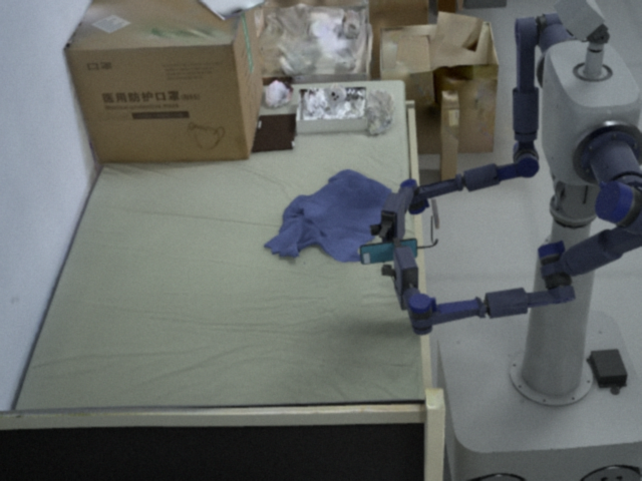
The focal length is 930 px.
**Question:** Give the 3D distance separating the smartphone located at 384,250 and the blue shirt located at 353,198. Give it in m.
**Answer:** 0.80 m

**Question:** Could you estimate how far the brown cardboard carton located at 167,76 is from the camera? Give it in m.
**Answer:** 3.37 m

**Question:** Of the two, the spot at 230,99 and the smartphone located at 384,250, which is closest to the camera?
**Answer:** the smartphone located at 384,250

